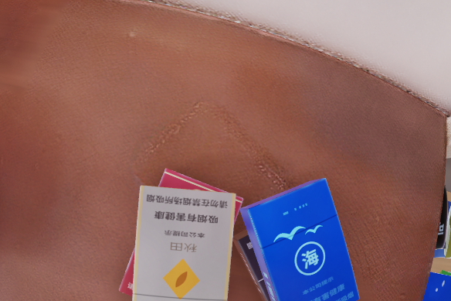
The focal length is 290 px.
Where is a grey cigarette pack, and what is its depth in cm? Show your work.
Location: (189, 282)
Edges: (134, 258), (230, 266)
Size in pixels = sqrt((230 - 134)^2 + (266 - 258)^2) = 96 px
Real size ≈ 5.5 cm
Distance from the camera = focal length * real size / size in pixels = 290 * 5.5 / 96 = 16.6 cm
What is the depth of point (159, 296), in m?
0.153
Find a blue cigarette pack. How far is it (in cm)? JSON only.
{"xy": [303, 259], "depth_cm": 16.3}
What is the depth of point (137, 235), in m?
0.157
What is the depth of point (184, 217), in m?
0.161
